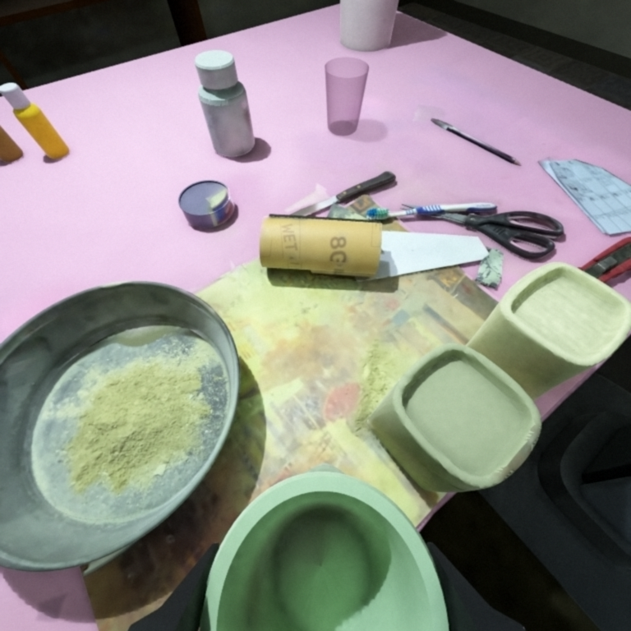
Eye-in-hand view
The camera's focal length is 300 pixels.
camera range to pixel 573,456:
59 centimetres
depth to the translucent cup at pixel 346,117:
48 centimetres
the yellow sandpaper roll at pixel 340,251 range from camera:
32 centimetres
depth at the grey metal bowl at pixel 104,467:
26 centimetres
